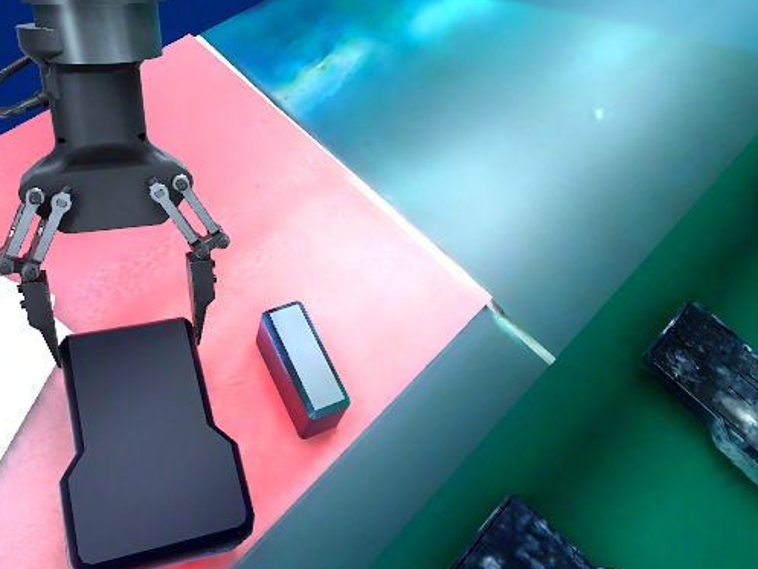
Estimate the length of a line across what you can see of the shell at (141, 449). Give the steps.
Physical size ≈ 14.3 cm
Opposite edges: (115, 328), (167, 564)
Apparent size = √((167 − 115)² + (564 − 328)²) = 242 px
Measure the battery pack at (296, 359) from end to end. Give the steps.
Physical size ≈ 9.2 cm
Opposite edges: (272, 308), (329, 428)
Apparent size = √((329 − 272)² + (428 − 308)²) = 133 px
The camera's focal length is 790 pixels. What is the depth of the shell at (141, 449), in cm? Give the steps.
Distance from the camera = focal length × physical size ÷ apparent size = 790 × 14.3 ÷ 242 = 46.7 cm
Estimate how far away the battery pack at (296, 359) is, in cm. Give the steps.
Distance from the camera = focal length × physical size ÷ apparent size = 790 × 9.2 ÷ 133 = 54.6 cm
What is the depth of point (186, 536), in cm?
43.2
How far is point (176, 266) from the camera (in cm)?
59.3
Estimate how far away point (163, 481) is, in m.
0.442
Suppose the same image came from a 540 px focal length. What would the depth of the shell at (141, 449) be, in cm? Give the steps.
Distance from the camera = focal length × physical size ÷ apparent size = 540 × 14.3 ÷ 242 = 31.9 cm
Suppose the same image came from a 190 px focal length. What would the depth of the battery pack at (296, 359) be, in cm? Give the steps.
Distance from the camera = focal length × physical size ÷ apparent size = 190 × 9.2 ÷ 133 = 13.1 cm
